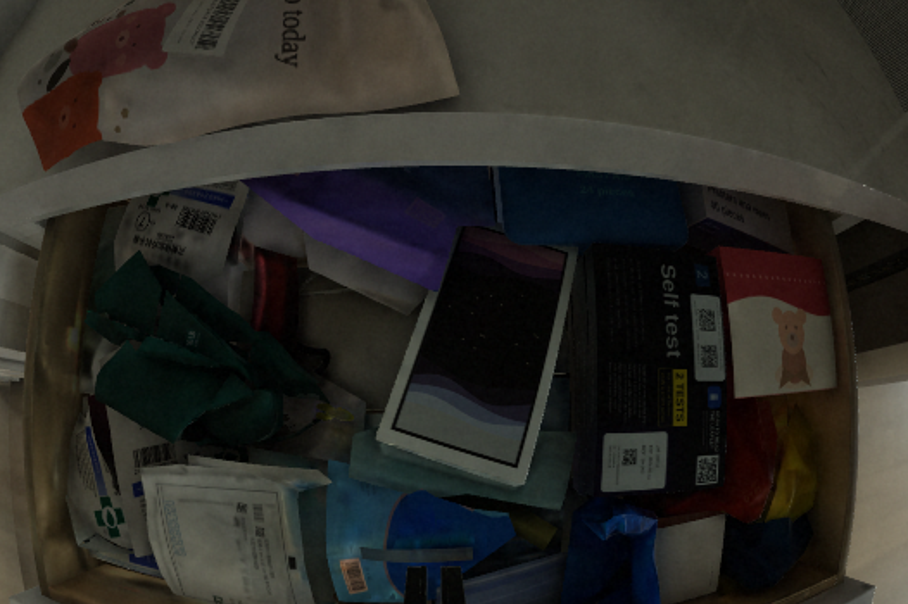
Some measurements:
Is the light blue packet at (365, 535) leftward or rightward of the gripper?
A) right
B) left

B

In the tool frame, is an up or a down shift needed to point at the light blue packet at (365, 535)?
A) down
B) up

A

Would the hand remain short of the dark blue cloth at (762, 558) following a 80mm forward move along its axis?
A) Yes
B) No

A

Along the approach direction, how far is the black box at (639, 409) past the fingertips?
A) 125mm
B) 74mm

A

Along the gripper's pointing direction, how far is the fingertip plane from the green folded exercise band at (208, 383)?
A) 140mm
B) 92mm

A

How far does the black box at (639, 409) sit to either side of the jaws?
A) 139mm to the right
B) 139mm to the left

A

